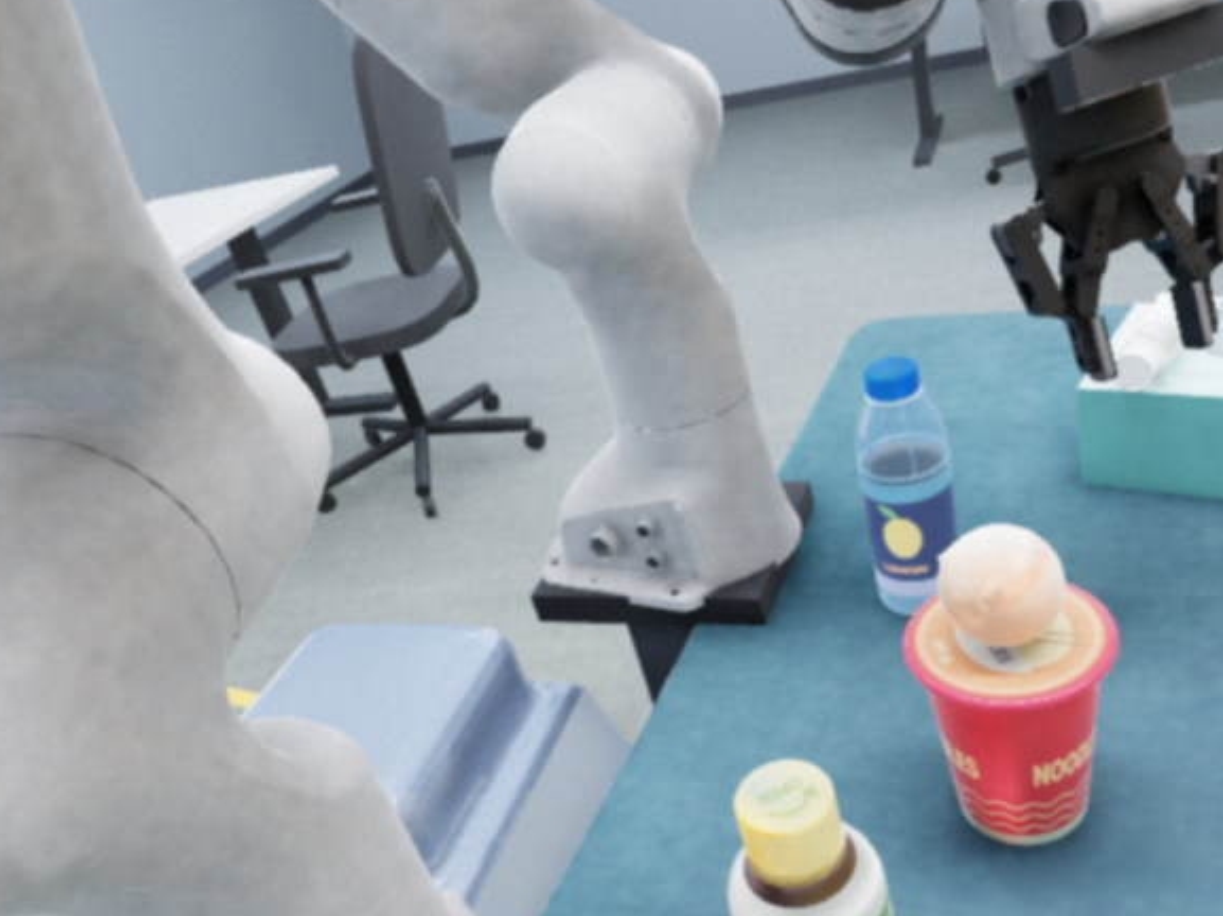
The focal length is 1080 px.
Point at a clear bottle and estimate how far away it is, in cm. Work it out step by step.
Position in the image: (884, 439)
Edges: (865, 507), (953, 493)
Apparent size = √((953 - 865)² + (507 - 493)²) = 89 px
Real size ≈ 6.2 cm
Depth = focal length × real size / apparent size = 1080 × 6.2 / 89 = 75.2 cm
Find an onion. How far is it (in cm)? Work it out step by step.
Position in the image: (995, 588)
Edges: (957, 540), (1046, 629)
Apparent size = √((1046 - 957)² + (629 - 540)²) = 126 px
Real size ≈ 6.2 cm
Depth = focal length × real size / apparent size = 1080 × 6.2 / 126 = 53.1 cm
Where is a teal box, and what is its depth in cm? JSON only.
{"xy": [1204, 420], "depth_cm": 81.7}
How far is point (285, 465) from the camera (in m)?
0.397
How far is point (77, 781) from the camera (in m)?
0.291
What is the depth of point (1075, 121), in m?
0.567
